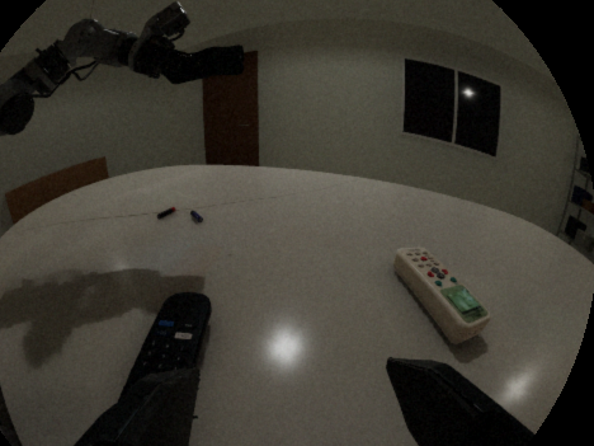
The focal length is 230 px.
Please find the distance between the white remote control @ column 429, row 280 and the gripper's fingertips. 17.9 cm
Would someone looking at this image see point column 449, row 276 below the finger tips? no
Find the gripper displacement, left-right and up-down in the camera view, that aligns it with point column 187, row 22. 12.9 cm to the left / 36.6 cm up
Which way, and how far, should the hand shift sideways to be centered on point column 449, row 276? 17.8 cm to the right
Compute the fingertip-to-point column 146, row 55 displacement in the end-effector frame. 17.2 cm to the left / 29.3 cm up / 13.1 cm forward
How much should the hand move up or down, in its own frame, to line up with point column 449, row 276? 1.1 cm up
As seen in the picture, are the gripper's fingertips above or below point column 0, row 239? below
